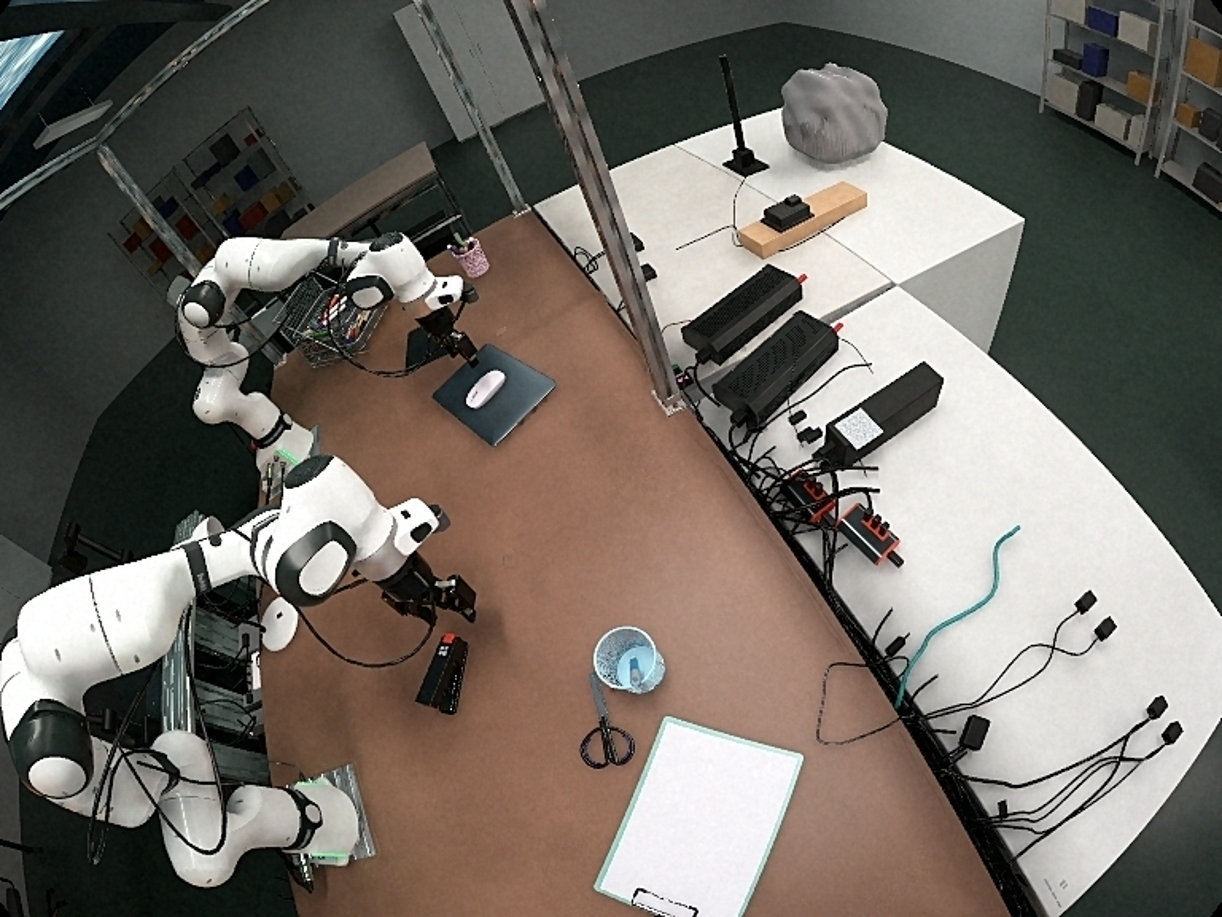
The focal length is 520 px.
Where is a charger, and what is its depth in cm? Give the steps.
Location: (769, 370)
Opposite edges: (754, 348), (793, 393)
Size in the image = sqrt((793 - 754)^2 + (393 - 348)^2) = 60 px
Real size ≈ 12.2 cm
Depth = focal length * real size / size in the image = 520 * 12.2 / 60 = 105.7 cm
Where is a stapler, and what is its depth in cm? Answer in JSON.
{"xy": [444, 680], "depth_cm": 81.6}
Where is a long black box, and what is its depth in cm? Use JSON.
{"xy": [860, 421], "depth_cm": 83.3}
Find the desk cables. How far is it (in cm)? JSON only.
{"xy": [987, 855], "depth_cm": 46.6}
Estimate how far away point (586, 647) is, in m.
0.842
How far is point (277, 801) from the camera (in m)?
0.604
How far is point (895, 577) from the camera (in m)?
0.754
